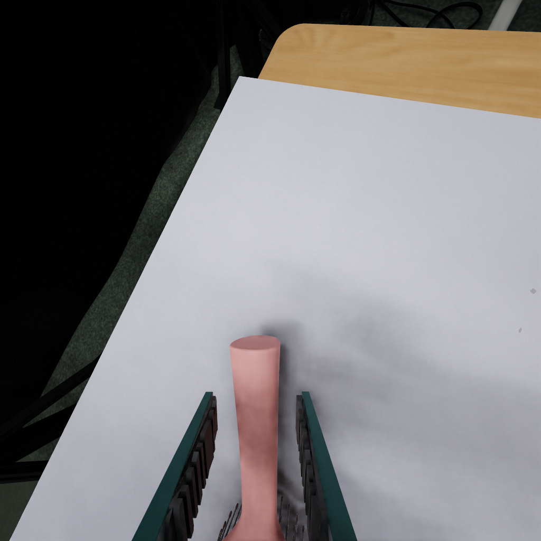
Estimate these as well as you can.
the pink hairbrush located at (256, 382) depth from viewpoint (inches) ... 4
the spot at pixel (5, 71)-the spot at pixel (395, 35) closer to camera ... spot at pixel (395, 35)
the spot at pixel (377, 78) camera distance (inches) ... 6
